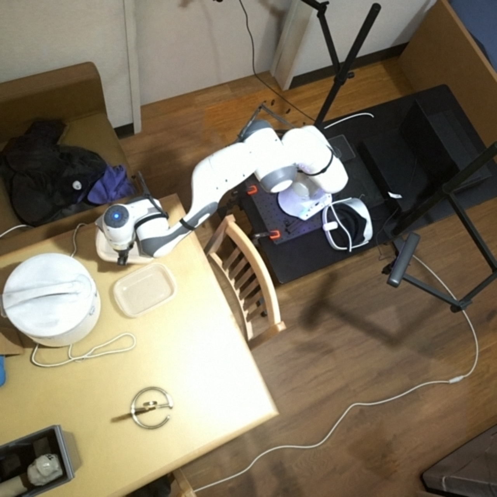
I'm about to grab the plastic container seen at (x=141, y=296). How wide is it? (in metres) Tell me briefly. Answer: 0.15 m wide.
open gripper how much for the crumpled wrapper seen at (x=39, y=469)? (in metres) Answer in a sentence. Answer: My estimate is 0.09 m.
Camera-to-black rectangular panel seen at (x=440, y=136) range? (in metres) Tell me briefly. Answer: About 2.18 m from the camera.
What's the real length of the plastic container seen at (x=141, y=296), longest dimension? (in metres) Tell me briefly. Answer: About 0.21 m.
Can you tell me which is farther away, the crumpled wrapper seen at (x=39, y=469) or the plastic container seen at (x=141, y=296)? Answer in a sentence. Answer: The plastic container sits farther back.
